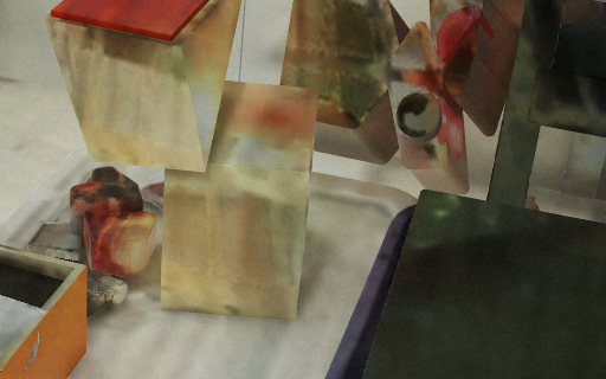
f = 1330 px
**What depth does the camera see pixel (302, 166) at? (in mm)**
887

**how far away is pixel (410, 259) from the camera in this shot
(in mm)**
932

**Compute the norm of the vector from pixel (302, 166) to the tapered box at (131, 50). (in mm)**
137

**Distance of the tapered box at (131, 50) from the lens? (in mm)**
843

**How far away from the viewer does pixel (341, 262) sit? (in mm)**
1011

**From where this photo was taken, how far away is pixel (180, 37)? (in mm)**
848

